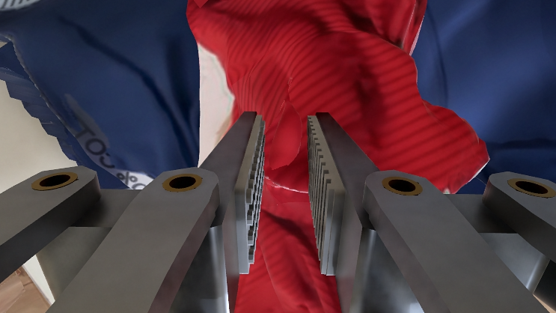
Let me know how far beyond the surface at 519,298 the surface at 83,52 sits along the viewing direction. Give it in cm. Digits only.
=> 16.8
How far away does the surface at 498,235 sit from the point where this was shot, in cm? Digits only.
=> 4.2
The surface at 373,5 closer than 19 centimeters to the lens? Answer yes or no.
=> Yes
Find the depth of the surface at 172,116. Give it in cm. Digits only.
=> 20.9
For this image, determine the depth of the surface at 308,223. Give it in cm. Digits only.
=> 13.6
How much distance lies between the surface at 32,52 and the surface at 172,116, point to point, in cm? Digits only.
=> 9.7
